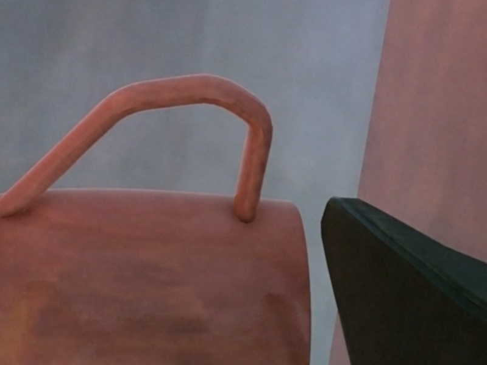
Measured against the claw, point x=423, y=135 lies right.
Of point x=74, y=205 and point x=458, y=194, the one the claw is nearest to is point x=74, y=205.
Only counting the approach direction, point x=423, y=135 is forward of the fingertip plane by 5.3 cm.
